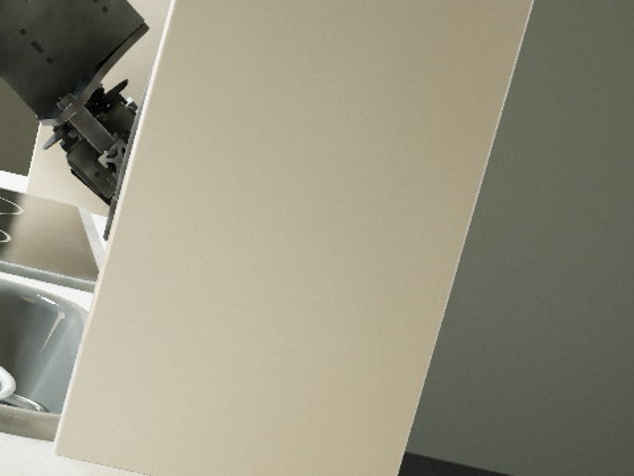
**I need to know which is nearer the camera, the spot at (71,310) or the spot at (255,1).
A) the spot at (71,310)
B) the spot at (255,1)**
B

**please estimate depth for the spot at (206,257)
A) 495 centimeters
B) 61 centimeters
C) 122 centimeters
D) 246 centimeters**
B

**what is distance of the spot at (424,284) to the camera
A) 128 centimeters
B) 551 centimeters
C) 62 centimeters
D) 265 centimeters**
C

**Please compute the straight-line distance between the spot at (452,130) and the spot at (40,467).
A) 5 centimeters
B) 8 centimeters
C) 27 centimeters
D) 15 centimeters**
D

